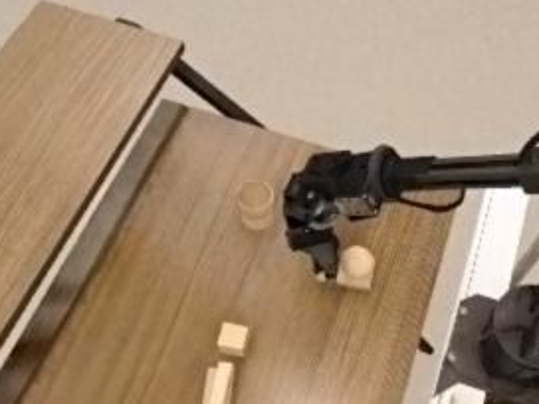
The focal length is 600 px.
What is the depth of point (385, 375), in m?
0.720
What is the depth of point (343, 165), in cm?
53.0
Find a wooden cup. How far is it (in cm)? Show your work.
Location: (250, 204)
Edges: (255, 180), (255, 229)
Size in the image = 229 - 180 = 49 px
True size ≈ 6.5 cm
Distance from the camera = focal length * true size / size in the image = 600 * 6.5 / 49 = 79.6 cm
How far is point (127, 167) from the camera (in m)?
0.826
